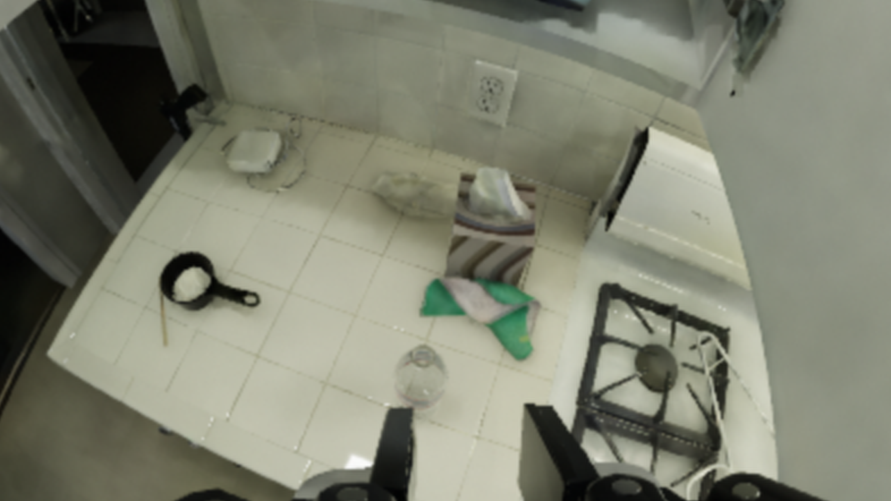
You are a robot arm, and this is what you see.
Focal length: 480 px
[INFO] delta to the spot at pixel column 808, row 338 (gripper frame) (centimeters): 17.6 to the right / 0.5 up / 7.9 forward
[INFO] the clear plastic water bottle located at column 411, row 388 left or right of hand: left
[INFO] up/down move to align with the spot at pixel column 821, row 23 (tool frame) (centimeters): 16.8 up
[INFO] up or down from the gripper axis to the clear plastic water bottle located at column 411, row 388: down
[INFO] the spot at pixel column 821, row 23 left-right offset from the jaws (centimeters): 19.1 to the right
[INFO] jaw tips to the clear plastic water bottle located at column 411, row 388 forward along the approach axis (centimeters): 38.5
